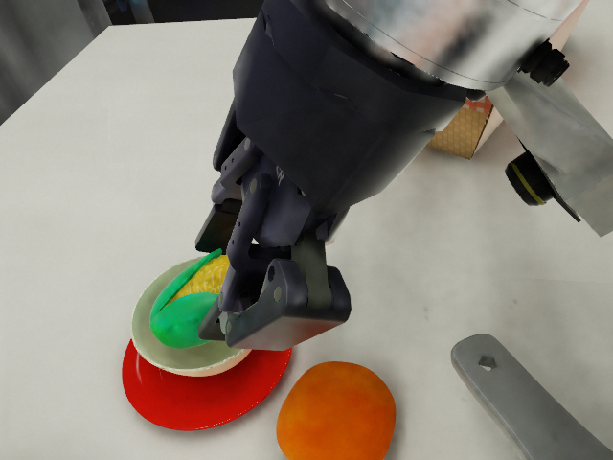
What's the distance between the orange rounded toy food near (326, 404) and the point at (132, 295)?
Around 18.1 centimeters.

Tell me which of the point at (90, 72) and the orange rounded toy food near (326, 404) is more distant from the lens.
The point at (90, 72) is farther.

The point at (322, 144): more than 10 centimeters from the lens or not?
yep

How far does the camera sit from the point at (132, 295)?
33.8 centimeters, roughly.

Which is nearer to us in this shot, the point at (185, 366) or the point at (137, 40)?
The point at (185, 366) is closest.

camera to the point at (352, 104) distance pls
14.0 centimeters or so.

